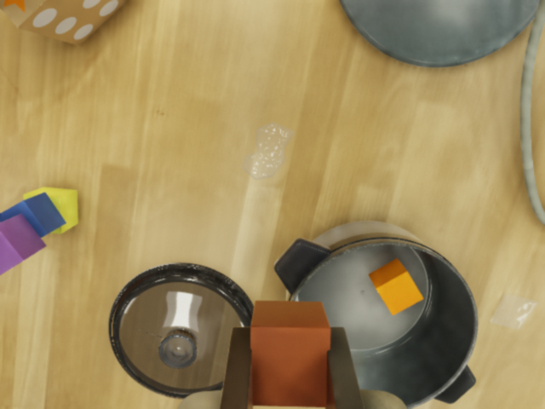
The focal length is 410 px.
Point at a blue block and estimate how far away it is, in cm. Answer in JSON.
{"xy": [43, 216], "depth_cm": 26.4}
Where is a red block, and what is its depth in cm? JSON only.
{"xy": [278, 380], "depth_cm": 12.6}
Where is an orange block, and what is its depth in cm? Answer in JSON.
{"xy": [400, 296], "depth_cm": 29.2}
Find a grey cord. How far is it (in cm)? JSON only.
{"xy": [526, 82], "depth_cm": 25.9}
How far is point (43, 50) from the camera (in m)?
0.28
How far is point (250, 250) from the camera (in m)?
0.32
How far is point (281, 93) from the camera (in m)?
0.29
